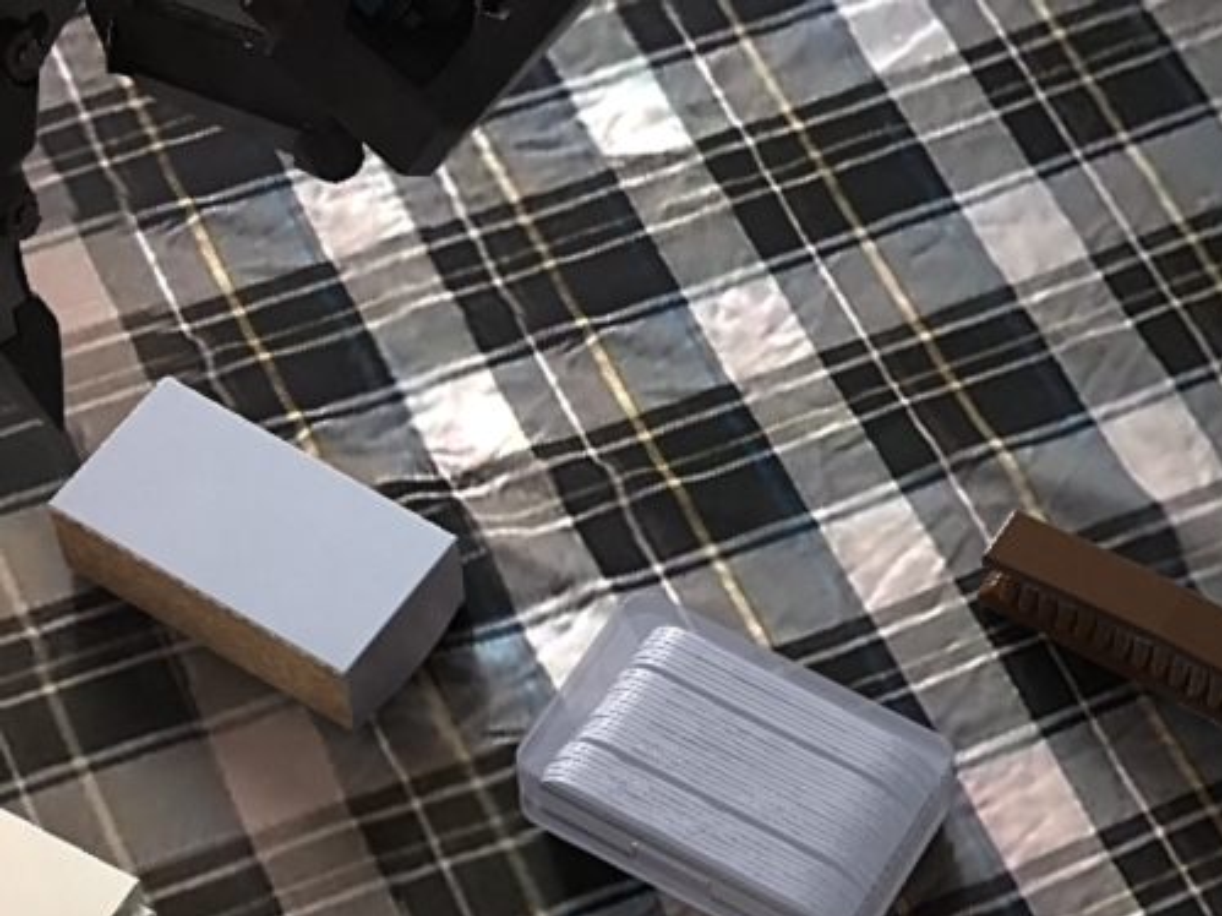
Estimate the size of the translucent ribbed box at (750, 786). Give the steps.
True size ≈ 8.1 cm
Edge pixels: (560, 687), (910, 869)
Size in pixels = sqrt((910 - 560)^2 + (869 - 687)^2) = 394 px
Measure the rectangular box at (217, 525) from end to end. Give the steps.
True size ≈ 8.2 cm
Edge pixels: (93, 454), (430, 649)
Size in pixels = sqrt((430 - 93)^2 + (649 - 454)^2) = 389 px
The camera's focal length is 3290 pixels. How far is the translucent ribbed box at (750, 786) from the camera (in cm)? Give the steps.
Depth = focal length * true size / size in pixels = 3290 * 8.1 / 394 = 67.6 cm
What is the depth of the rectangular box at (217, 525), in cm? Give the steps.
Depth = focal length * true size / size in pixels = 3290 * 8.2 / 389 = 69.4 cm
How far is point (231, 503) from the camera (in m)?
0.69
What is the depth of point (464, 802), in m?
0.68
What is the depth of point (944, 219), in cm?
77.2
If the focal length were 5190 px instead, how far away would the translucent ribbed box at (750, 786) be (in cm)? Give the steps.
Depth = focal length * true size / size in pixels = 5190 * 8.1 / 394 = 106.7 cm
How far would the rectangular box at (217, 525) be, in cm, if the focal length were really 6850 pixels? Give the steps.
Depth = focal length * true size / size in pixels = 6850 * 8.2 / 389 = 144.4 cm
